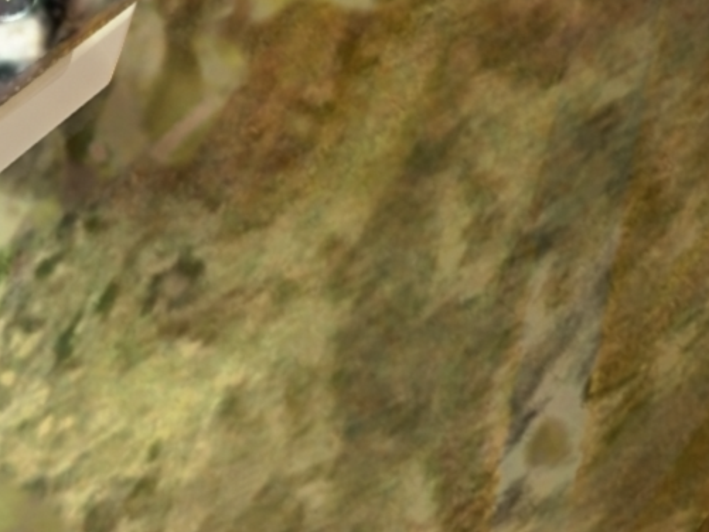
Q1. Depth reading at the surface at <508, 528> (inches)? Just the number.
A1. 17.3

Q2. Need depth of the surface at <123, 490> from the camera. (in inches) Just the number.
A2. 16.1

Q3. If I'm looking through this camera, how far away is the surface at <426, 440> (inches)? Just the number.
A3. 17.1

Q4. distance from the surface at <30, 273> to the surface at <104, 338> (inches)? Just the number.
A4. 1.2

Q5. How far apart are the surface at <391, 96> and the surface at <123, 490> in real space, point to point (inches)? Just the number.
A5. 5.9

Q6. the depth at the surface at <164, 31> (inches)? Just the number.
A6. 16.6

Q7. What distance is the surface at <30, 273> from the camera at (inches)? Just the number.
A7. 16.0

